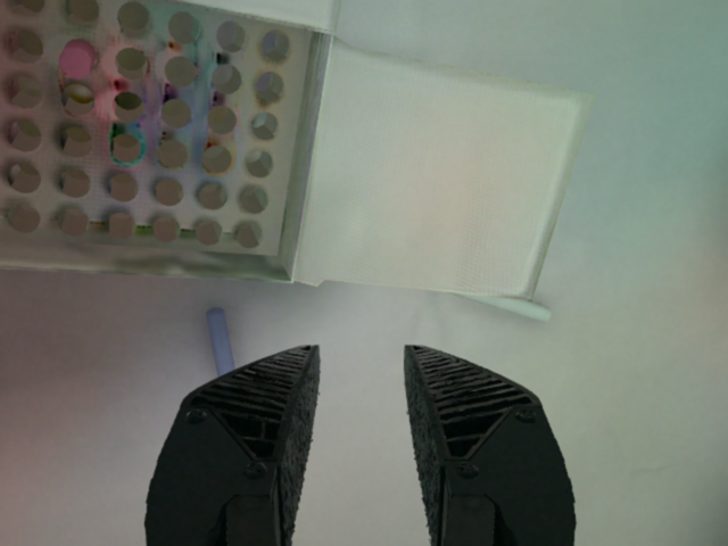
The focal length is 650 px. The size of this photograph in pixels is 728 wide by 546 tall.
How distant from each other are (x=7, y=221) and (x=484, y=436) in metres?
0.152

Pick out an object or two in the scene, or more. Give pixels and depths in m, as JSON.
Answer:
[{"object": "violet chalk stick", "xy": [220, 329], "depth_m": 0.283}, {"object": "pink chalk stick", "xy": [72, 57], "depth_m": 0.167}]

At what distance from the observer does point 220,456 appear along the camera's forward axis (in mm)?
131

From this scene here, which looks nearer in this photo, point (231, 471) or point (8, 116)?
point (231, 471)

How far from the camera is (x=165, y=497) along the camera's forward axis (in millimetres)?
120

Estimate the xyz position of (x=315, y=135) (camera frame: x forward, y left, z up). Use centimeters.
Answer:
(19.3, 1.4, 4.1)

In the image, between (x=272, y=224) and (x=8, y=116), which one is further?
(x=272, y=224)

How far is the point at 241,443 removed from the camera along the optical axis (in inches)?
5.34

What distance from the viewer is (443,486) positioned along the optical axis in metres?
0.131

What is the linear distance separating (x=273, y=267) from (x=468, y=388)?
8.7cm

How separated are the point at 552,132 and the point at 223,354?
0.569 ft

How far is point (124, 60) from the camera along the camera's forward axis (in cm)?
23.5

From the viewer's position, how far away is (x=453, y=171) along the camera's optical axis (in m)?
0.189

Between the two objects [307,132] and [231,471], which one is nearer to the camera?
[231,471]

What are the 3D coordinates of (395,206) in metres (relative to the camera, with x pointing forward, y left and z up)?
(0.195, -0.009, 0.020)

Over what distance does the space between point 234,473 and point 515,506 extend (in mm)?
53

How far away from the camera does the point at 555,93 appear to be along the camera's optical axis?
0.177 meters

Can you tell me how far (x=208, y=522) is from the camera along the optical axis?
0.114 meters
